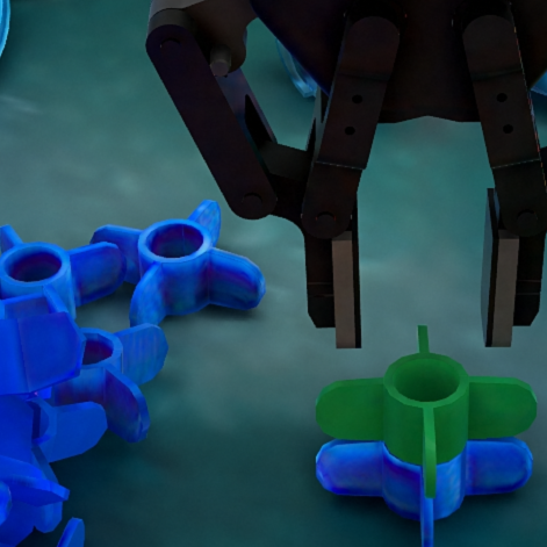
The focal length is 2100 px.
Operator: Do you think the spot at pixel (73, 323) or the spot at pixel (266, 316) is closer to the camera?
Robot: The spot at pixel (73, 323).
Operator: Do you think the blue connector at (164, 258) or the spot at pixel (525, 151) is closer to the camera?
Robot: The spot at pixel (525, 151).
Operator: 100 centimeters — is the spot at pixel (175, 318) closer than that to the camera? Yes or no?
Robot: Yes.
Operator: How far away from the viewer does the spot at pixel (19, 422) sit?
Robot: Approx. 54.1 centimeters.
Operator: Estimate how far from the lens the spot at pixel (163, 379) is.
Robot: Approx. 59.7 centimeters.
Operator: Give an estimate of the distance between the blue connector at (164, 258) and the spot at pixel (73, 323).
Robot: Approx. 8.0 centimeters.
